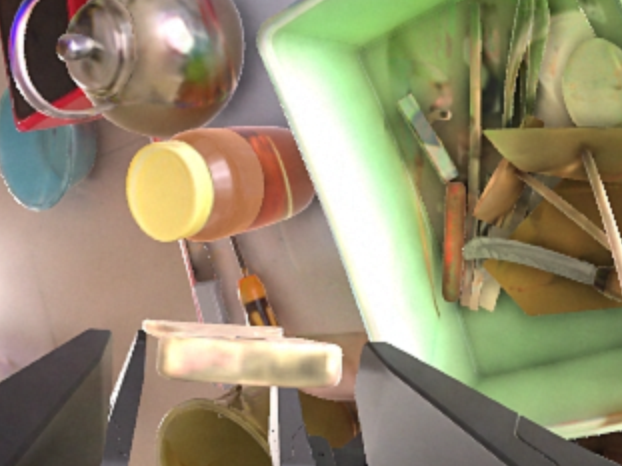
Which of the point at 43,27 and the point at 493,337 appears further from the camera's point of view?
the point at 43,27

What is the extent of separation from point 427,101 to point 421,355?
0.189 meters

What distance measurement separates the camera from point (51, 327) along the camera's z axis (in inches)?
63.71

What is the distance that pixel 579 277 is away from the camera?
42.0 cm

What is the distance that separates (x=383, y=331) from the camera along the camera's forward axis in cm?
41.0

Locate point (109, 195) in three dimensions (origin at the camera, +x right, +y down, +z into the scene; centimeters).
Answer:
(-45.1, -9.1, 139.0)

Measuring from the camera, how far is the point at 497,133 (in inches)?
16.27

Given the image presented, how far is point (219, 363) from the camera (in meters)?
0.078

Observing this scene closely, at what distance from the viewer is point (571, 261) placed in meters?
0.420

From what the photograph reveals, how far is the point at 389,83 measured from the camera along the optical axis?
0.495 meters

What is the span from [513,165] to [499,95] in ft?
0.191

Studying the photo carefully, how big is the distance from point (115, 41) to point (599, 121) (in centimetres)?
36.5

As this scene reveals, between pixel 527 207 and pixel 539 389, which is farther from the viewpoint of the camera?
pixel 527 207

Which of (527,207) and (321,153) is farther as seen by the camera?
(527,207)

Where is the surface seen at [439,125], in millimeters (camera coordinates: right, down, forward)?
(98, -82, 479)

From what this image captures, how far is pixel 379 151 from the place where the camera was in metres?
0.477

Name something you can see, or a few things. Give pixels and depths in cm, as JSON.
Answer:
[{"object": "steel kettle", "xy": [167, 95], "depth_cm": 51.8}, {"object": "light wooden spatula", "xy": [215, 365], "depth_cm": 7.8}, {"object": "kettle lid", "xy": [95, 33], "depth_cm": 49.4}]

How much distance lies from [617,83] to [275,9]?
293 mm
